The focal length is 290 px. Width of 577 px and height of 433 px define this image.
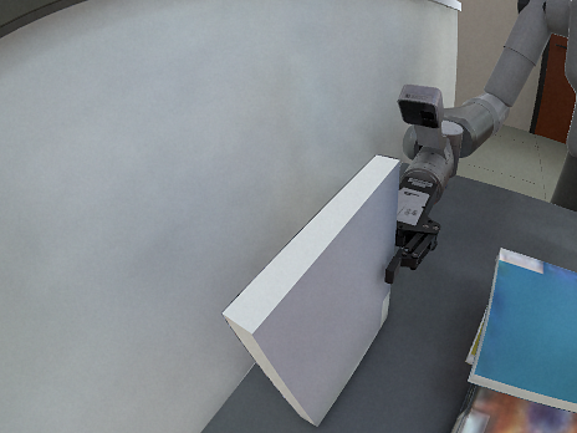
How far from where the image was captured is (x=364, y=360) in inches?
12.19

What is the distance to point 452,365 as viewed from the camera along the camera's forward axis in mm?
274

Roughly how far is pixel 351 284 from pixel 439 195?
203mm

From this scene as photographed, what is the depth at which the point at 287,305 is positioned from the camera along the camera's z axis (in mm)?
138

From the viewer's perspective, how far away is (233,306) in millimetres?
135

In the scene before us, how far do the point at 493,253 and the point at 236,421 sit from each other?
0.446 m

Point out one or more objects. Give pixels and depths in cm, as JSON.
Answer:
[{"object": "blue book", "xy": [562, 335], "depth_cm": 17.0}]

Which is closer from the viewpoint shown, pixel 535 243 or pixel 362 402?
pixel 362 402

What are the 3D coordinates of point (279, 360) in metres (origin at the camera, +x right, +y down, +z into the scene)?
(-0.007, 0.078, 0.147)

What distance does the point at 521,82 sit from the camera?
1.499 ft

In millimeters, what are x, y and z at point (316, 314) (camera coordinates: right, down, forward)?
(16, 59, 168)

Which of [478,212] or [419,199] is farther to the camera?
[478,212]

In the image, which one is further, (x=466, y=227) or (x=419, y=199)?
(x=466, y=227)

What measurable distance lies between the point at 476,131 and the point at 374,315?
358mm

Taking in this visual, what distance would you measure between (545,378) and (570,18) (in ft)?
2.138

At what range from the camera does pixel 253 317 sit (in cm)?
12.8

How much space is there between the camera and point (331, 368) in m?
0.226

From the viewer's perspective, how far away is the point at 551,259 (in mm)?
340
